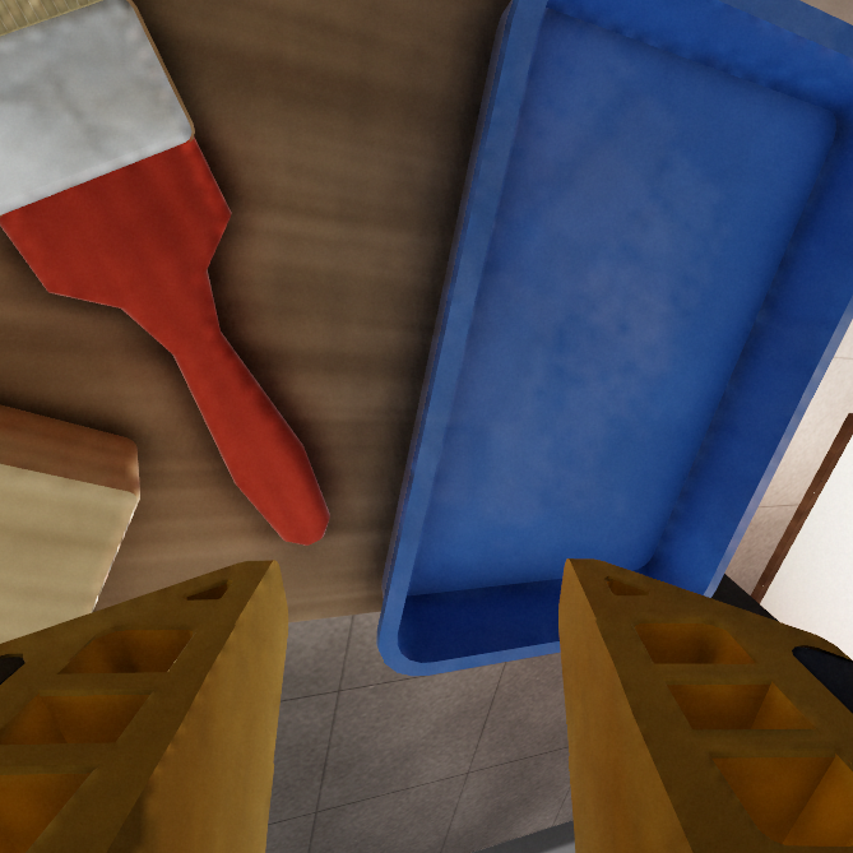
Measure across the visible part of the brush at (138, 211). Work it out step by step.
Actual size: about 4.8 cm
Edge pixels: (41, 282), (206, 162)
Apparent size = sqrt((206 - 41)^2 + (282 - 162)^2) = 204 px
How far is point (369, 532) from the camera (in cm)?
25.3
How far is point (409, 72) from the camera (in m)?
0.18
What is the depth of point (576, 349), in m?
0.24
